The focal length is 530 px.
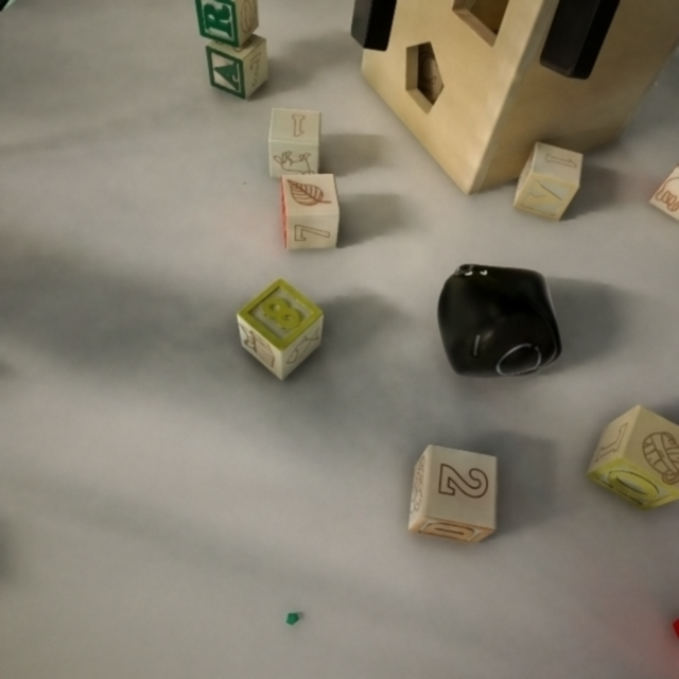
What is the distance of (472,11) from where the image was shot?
0.395m

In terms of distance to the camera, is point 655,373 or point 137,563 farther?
point 655,373

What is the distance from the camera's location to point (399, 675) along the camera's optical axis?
8.13 inches

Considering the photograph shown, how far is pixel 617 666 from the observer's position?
0.214m

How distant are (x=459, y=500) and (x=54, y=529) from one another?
0.169 metres

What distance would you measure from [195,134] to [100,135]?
61 mm

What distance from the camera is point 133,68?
383 mm

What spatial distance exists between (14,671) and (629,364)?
1.029 feet

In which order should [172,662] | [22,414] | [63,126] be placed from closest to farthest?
[172,662] → [22,414] → [63,126]

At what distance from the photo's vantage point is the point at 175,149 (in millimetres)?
344

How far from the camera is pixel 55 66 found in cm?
37.7

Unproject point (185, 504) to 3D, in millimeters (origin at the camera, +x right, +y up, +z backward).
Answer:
(-68, -72, -233)

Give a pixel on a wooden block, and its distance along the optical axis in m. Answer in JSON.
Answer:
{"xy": [442, 494], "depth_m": 0.213}

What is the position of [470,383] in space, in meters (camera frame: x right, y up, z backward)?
(0.068, -0.023, -0.274)

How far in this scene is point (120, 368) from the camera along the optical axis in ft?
0.862

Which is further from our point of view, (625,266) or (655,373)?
(625,266)

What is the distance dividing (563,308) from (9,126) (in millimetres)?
365

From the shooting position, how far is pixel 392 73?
1.199 feet
